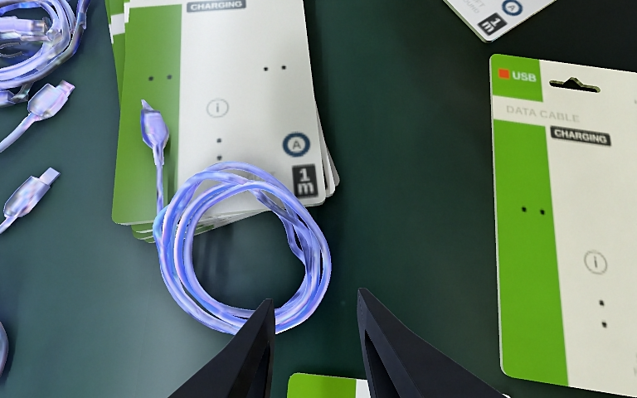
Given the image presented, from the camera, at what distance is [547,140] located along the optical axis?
0.519 ft

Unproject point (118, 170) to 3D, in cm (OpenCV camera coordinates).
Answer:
(-10.0, -1.4, 13.6)

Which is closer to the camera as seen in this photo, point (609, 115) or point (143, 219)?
point (143, 219)

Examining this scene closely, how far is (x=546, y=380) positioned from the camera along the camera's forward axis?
12.7 centimetres

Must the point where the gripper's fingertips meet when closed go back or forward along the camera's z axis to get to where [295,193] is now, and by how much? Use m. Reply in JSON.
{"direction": "forward", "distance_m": 0.026}

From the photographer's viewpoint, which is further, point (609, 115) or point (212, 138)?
point (609, 115)

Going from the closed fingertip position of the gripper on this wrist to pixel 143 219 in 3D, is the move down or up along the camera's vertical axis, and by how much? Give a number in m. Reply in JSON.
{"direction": "up", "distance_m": 0.032}

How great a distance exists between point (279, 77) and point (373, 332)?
0.133 m

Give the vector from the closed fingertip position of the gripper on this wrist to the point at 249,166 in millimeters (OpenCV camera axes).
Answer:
(-30, -57, 15)

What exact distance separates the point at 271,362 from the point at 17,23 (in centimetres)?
22.6

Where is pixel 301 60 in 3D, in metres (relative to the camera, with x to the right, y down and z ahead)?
(-0.010, -0.078, 0.153)

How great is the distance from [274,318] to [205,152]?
3.44 inches

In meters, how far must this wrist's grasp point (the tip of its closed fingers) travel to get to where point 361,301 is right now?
0.020

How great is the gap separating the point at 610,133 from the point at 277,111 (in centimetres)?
19.4

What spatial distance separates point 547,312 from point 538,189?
64mm

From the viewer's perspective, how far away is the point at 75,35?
0.168 m

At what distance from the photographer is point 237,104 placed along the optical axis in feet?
0.479

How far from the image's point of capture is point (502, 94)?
0.166 m

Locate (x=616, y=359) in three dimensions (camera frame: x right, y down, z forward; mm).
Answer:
(142, 76, 130)

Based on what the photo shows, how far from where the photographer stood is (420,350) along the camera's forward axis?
0.204 ft

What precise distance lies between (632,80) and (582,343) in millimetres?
163

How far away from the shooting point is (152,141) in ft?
0.438

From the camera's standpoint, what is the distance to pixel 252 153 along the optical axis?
139 millimetres

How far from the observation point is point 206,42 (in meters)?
0.156
